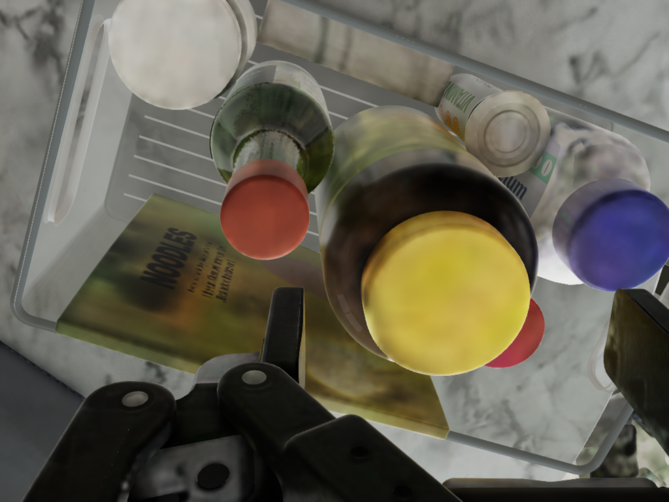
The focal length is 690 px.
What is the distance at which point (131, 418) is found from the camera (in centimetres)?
10.3

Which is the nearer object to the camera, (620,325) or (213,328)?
(620,325)

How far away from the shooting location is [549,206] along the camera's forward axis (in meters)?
0.269

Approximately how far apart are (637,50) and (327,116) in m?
0.190

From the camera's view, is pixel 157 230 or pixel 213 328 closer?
pixel 213 328

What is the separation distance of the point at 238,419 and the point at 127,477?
19mm

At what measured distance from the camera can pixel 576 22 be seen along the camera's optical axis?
35.7cm

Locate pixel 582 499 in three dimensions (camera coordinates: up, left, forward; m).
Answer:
(-0.033, -0.033, 0.092)

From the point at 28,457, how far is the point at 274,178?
253 millimetres

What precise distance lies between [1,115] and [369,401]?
24.6 centimetres

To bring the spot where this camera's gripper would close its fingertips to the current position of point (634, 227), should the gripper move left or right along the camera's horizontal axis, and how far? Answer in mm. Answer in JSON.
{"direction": "right", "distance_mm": 78}

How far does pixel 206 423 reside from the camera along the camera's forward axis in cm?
11.1

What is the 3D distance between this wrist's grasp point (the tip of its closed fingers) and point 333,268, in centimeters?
8.2

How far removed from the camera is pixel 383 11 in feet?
1.147

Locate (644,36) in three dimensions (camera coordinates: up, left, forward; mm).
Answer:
(112, -161, 361)

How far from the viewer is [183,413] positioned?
0.114m

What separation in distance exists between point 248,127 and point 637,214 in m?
0.141

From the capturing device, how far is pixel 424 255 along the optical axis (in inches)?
8.66

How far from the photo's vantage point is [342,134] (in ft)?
1.102

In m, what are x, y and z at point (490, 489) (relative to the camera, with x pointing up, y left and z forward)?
(-0.032, -0.021, 0.093)

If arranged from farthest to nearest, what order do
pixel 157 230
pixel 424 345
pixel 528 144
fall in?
pixel 157 230 → pixel 528 144 → pixel 424 345

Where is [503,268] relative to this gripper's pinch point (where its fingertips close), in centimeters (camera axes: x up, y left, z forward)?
(0.9, -2.6, 5.4)

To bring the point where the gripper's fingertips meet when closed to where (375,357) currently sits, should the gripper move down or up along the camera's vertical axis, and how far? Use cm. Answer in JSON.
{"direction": "down", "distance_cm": 3.1}

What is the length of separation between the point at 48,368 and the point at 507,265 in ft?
0.985

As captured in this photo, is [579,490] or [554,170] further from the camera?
[554,170]

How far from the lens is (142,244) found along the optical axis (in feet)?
0.990

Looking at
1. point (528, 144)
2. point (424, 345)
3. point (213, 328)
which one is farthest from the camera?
point (528, 144)
